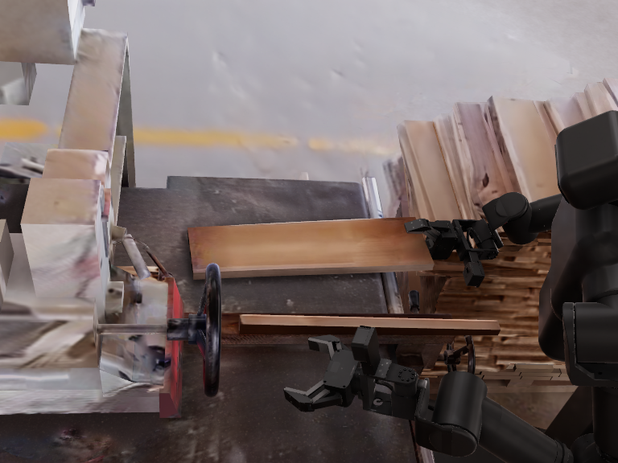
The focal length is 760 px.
viewer distance to the spot at pixel [611, 337]: 3.5 ft
deeper of the black handwheel at pixel [207, 337] and the spot at pixel [92, 0]: the spot at pixel [92, 0]
the spot at pixel [495, 310] depth: 7.0 ft
depth at the long wooden strip at pixel [269, 321]: 4.9 ft
distance camera to the stacked wooden plank at pixel [465, 163]: 6.9 ft
depth of the spot at pixel [544, 233]: 6.3 ft
